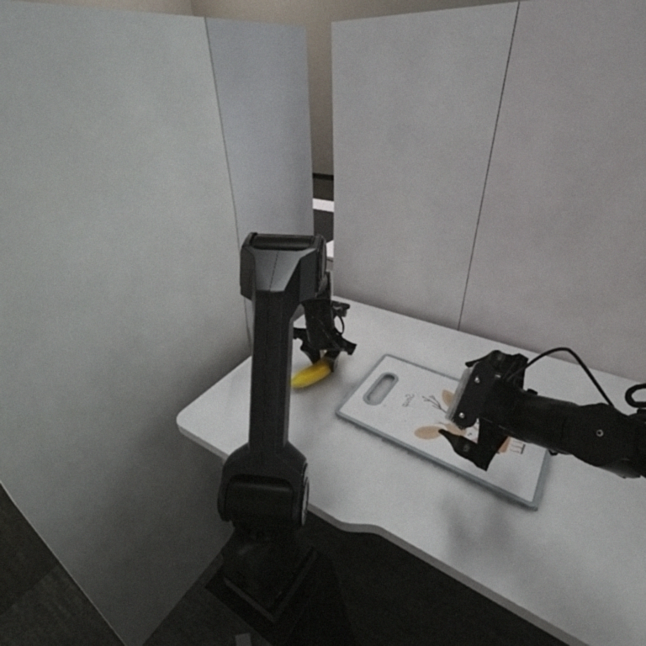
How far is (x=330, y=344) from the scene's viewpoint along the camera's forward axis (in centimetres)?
81.5

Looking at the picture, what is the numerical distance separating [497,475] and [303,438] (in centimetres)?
33.5

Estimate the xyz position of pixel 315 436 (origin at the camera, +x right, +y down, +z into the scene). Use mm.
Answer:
(-13, 212, 733)

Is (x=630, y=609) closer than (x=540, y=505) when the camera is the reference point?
Yes

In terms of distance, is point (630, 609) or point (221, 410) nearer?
point (630, 609)

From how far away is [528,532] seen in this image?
572 mm

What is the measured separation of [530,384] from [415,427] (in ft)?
0.962

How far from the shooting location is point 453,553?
552mm

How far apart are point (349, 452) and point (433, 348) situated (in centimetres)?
37.1

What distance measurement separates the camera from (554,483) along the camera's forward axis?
25.11 inches

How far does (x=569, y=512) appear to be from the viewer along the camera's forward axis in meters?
0.596

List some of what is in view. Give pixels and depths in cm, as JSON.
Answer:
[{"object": "yellow banana", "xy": [301, 381], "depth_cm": 82.1}]

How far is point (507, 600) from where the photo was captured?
1.658ft

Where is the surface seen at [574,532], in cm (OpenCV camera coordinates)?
(36.4, 30.3, 57.1)

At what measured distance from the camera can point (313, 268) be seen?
447 millimetres

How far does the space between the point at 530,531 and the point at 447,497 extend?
4.72 inches

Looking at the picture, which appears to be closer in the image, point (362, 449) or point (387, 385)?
point (362, 449)

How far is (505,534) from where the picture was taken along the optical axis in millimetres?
571
